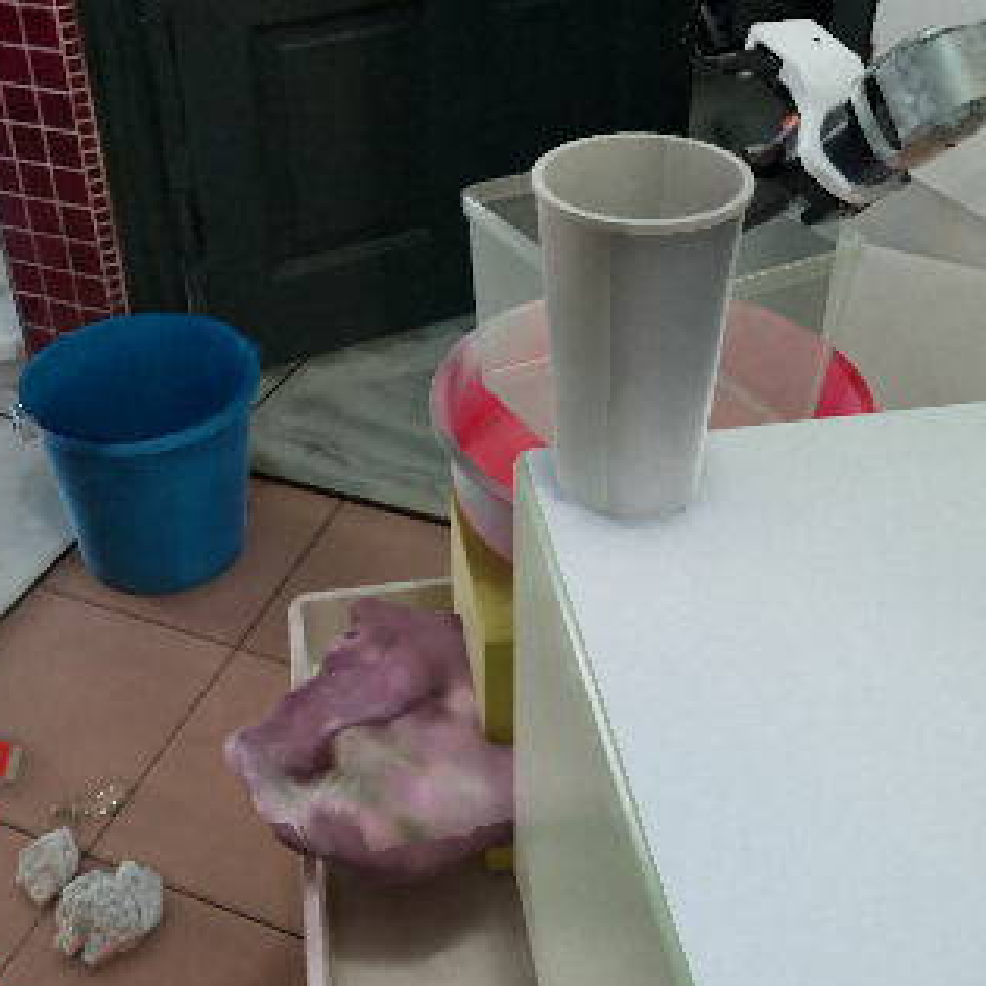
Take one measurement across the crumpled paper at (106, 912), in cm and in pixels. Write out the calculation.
Real span ≈ 8.2 cm
Opposite edges: (89, 873), (124, 950)
Apparent span = √((124 - 89)² + (950 - 873)²) = 85 px
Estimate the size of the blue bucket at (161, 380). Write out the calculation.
Real span ≈ 35.0 cm
Opposite edges: (117, 590), (142, 313)
Apparent span = √((142 - 117)² + (590 - 313)²) = 278 px
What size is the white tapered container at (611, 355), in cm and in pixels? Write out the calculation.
Real span ≈ 16.6 cm
Opposite edges: (643, 135), (643, 518)
Apparent span = 518 - 135 = 383 px
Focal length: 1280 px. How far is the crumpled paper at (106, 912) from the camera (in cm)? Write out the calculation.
Distance from the camera = focal length · real span / apparent span = 1280 · 8.2 / 85 = 123.5 cm
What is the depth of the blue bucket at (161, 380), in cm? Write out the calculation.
Distance from the camera = focal length · real span / apparent span = 1280 · 35.0 / 278 = 161.2 cm
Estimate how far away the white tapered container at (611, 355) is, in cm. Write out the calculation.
Distance from the camera = focal length · real span / apparent span = 1280 · 16.6 / 383 = 55.5 cm
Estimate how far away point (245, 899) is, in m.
1.233
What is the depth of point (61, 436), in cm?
142.7
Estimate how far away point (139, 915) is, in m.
1.188
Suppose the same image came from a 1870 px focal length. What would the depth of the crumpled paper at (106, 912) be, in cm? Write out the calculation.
Distance from the camera = focal length · real span / apparent span = 1870 · 8.2 / 85 = 180.4 cm
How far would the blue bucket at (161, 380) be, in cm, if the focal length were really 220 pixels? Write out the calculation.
Distance from the camera = focal length · real span / apparent span = 220 · 35.0 / 278 = 27.7 cm
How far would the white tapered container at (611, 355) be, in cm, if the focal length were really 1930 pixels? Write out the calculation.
Distance from the camera = focal length · real span / apparent span = 1930 · 16.6 / 383 = 83.7 cm
